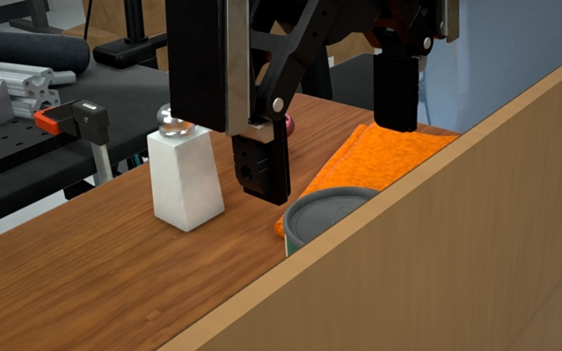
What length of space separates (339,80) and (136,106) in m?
0.850

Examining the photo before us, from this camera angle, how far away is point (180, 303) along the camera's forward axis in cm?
37.1

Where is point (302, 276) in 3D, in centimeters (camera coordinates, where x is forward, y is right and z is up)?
(10.3, 0.3, -1.6)

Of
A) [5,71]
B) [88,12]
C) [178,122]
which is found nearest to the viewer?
[178,122]

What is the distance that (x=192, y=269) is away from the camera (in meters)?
0.399

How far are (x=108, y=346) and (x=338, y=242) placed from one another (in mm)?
266

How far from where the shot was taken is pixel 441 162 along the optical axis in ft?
0.434

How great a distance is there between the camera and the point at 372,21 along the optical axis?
0.286 metres

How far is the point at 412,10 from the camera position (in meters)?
0.294

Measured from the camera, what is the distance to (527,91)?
163mm

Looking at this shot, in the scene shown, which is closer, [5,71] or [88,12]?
[5,71]

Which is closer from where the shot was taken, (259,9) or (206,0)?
(206,0)

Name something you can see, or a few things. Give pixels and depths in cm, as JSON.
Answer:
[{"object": "white salt shaker", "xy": [191, 186], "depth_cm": 42.7}]

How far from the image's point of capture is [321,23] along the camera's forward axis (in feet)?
0.825

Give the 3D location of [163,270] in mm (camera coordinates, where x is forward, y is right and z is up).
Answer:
(400, -71, -57)

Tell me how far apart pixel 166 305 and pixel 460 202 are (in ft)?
0.853

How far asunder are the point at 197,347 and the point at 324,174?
0.385 meters

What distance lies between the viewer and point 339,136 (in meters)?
0.550
